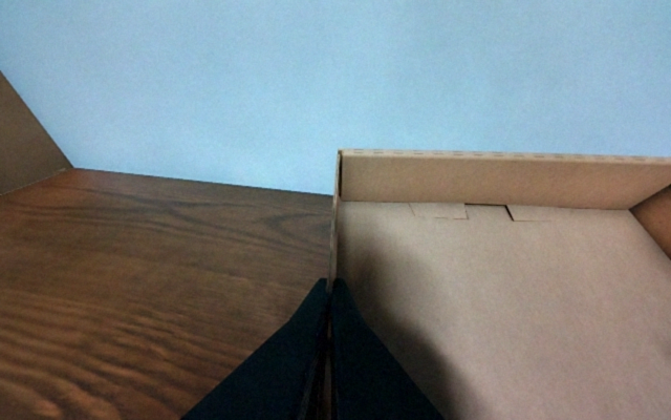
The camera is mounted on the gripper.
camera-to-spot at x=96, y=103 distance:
39.0 cm.
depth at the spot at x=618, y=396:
8.9 cm.
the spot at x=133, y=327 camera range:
21.5 cm.
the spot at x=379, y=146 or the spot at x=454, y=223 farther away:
The spot at x=379, y=146.
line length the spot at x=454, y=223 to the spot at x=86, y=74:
59.7 cm.
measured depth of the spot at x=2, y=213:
35.2 cm.
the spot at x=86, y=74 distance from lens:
36.1 cm.
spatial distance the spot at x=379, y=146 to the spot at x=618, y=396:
32.7 cm.
